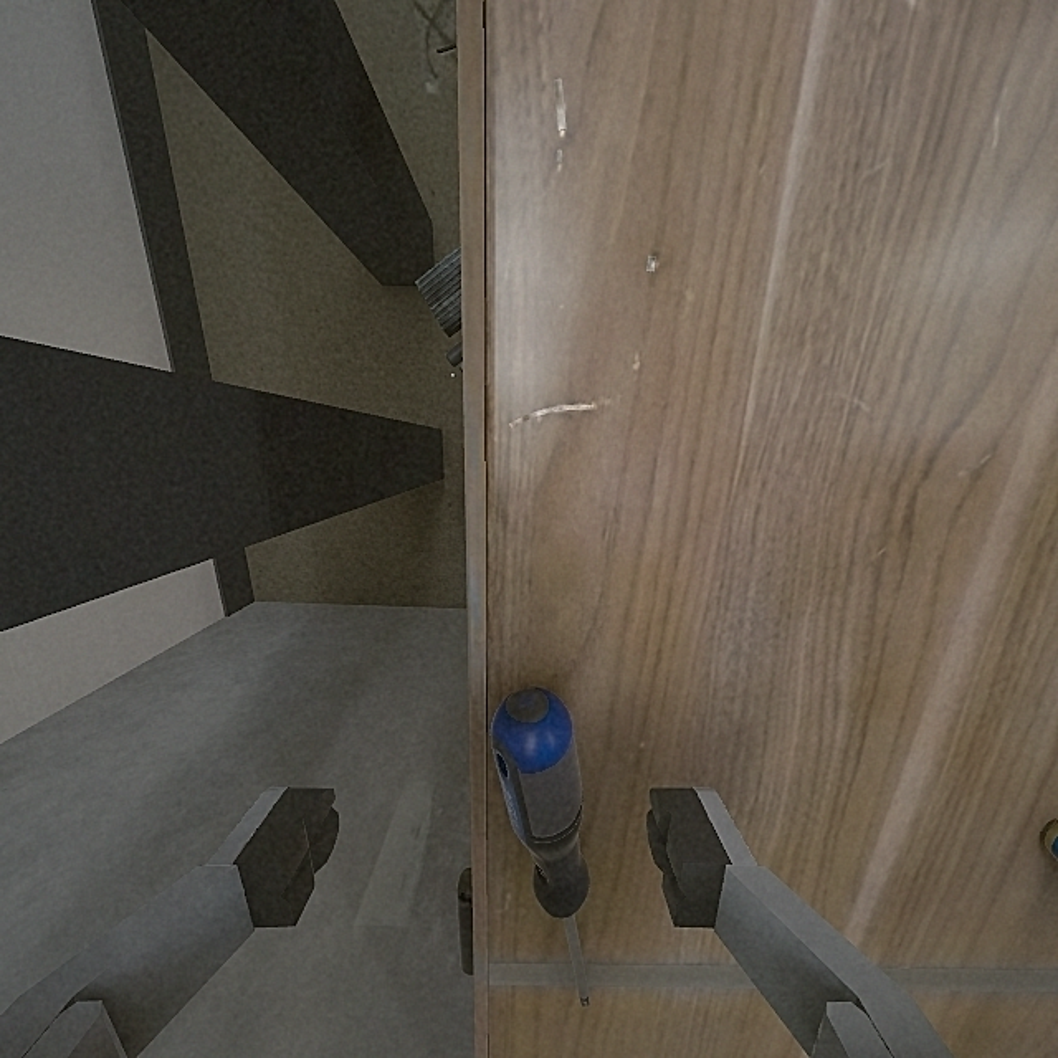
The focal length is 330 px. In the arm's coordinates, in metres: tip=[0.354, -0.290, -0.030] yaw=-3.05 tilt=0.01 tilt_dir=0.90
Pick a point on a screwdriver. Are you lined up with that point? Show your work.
Screwdriver: pixel (531, 716)
Going straight down, the gripper lands at: (509, 650)
Offset right in the image ≈ 0.009 m
Offset up in the image ≈ -0.011 m
Image right, in the arm's axes = (cos(yaw), sin(yaw)) = (cos(-3.05), sin(-3.05)) = (-0.996, -0.091)
Image up, in the arm's axes = (-sin(yaw), cos(yaw)) = (0.091, -0.996)
Move = offset right × image right + offset up × image up = 0.009 × (-0.996, -0.091) + (-0.011) × (0.091, -0.996) = (-0.010, 0.010) m
Goal = tip + move = (0.354, -0.290) + (-0.010, 0.010) = (0.344, -0.280) m
Distance to move = √((-0.010)² + 0.010²) = 0.014 m
Lined up (within 0.02 m)? 0.014 < 0.02, so yes
